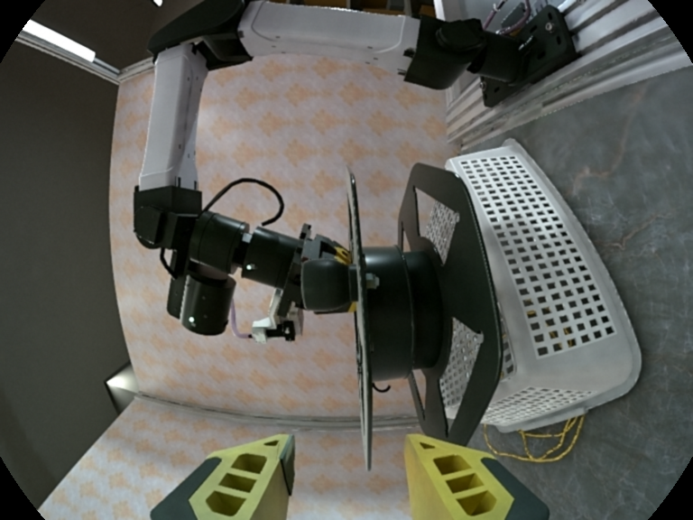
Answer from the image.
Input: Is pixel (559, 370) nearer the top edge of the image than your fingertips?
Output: yes
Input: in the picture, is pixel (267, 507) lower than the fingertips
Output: yes
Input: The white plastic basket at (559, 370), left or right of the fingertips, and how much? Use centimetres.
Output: right 15.2 cm
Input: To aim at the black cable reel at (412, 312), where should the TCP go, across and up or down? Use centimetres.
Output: right 4.5 cm / up 2.6 cm
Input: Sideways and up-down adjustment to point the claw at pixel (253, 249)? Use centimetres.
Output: left 9.0 cm / up 5.8 cm
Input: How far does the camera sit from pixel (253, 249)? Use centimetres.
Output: about 25.1 cm
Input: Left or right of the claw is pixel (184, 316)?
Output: left
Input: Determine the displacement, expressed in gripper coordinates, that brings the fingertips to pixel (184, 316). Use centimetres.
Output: left 17.5 cm / down 1.1 cm / forward 15.7 cm
